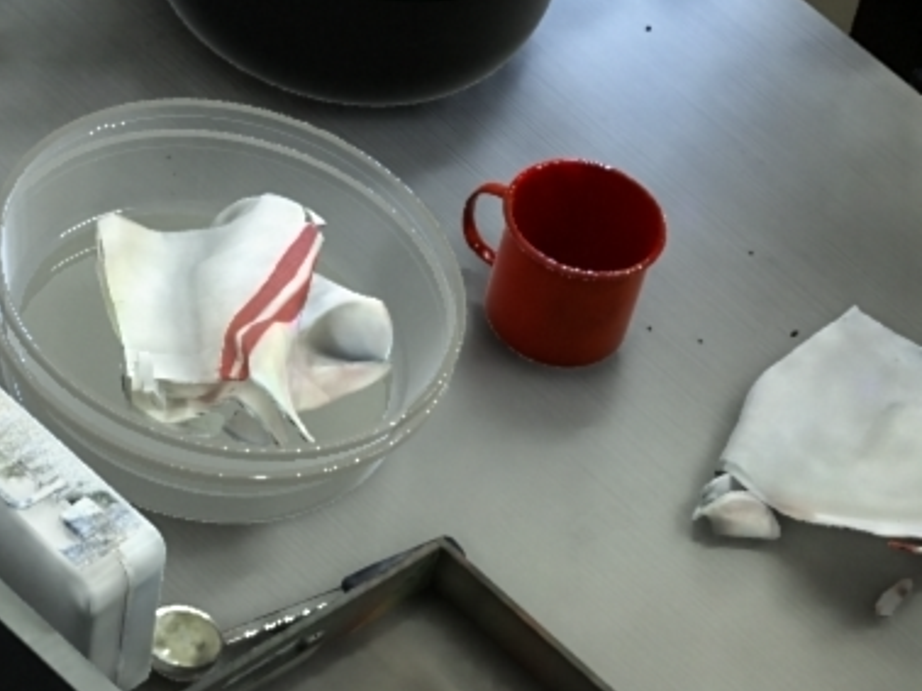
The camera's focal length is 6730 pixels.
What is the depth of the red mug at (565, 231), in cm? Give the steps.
True span ≈ 11.3 cm
Endpoints: (546, 161), (601, 360)
Span in the image = √((601 - 546)² + (360 - 161)²) = 206 px
Depth = focal length × true span / span in the image = 6730 × 11.3 / 206 = 369.2 cm
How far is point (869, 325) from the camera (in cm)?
370.6
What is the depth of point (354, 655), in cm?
351.5
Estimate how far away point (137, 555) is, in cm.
337.4
